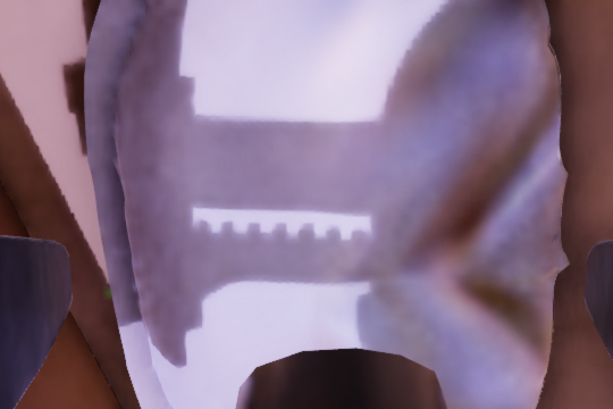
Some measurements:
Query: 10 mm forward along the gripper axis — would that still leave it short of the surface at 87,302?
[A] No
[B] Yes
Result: B
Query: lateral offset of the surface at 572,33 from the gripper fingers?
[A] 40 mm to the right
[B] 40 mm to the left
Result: A
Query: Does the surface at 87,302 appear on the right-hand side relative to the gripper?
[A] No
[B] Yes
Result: A
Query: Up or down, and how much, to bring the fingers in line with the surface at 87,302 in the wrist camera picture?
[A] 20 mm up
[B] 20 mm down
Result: B
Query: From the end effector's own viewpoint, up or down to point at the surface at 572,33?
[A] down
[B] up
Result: B
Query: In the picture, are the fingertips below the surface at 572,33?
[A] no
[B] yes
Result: B
